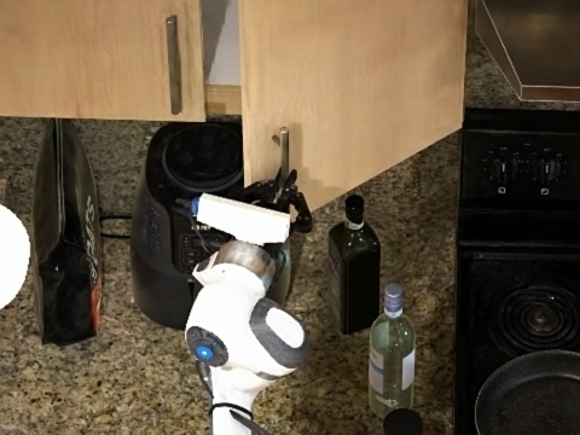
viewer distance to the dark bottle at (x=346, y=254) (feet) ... 16
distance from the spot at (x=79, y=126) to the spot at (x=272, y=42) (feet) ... 3
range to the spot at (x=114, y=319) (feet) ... 17
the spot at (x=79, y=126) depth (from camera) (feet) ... 17
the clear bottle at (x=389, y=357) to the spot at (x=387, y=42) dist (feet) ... 2
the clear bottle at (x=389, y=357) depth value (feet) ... 16
